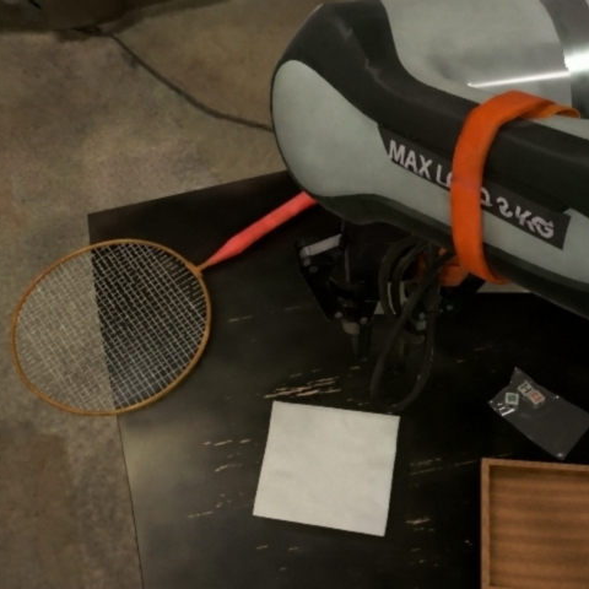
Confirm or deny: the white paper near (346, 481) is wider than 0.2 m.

no

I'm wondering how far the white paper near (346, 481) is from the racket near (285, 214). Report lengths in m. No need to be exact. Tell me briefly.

0.4 m or so.

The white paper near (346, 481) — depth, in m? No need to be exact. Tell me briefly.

Roughly 1.4 m.

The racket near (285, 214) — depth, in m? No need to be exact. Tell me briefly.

1.6 m or so.

